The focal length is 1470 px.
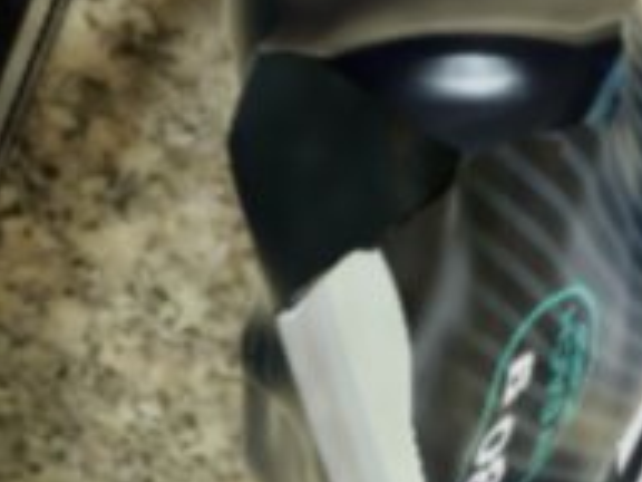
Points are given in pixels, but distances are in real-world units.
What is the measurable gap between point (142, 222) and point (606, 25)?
29.0cm

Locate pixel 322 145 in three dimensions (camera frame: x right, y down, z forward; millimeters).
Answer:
(1, -19, 296)

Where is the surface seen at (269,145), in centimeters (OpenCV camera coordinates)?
(-1.1, -2.0, 31.5)

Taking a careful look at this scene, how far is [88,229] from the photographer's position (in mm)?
561

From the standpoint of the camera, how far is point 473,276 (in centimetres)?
24.1

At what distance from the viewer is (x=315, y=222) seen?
0.304 metres

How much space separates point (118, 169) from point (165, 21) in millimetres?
61

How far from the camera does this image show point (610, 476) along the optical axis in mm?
391

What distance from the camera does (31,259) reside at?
1.870 feet

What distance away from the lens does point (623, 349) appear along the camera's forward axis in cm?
32.3

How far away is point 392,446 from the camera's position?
20.7 centimetres

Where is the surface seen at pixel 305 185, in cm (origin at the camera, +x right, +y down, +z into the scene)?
(-0.3, -1.1, 30.5)

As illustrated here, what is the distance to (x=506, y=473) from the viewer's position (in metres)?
0.281

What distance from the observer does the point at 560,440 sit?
0.987ft
